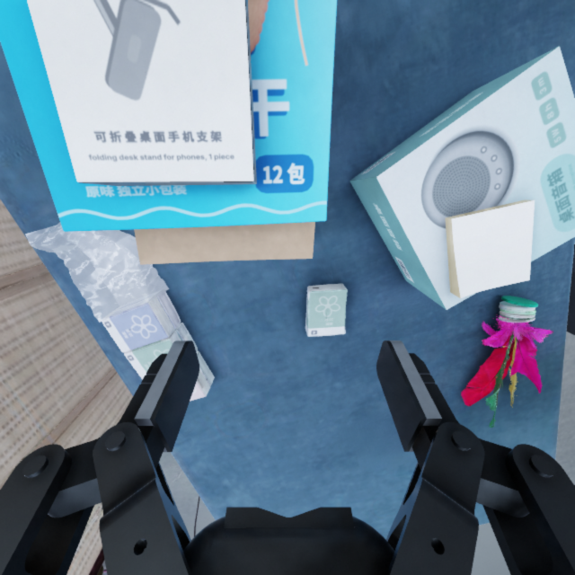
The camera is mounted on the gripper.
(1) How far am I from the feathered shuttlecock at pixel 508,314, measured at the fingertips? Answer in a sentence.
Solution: The feathered shuttlecock lies roughly 38.7 cm from the fingertips.
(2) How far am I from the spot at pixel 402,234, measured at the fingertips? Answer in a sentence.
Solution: The spot at pixel 402,234 lies roughly 18.7 cm from the fingertips.
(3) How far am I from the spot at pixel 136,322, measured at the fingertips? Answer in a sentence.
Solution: The spot at pixel 136,322 lies roughly 28.2 cm from the fingertips.
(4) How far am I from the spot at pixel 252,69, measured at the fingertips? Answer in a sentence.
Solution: The spot at pixel 252,69 lies roughly 12.3 cm from the fingertips.
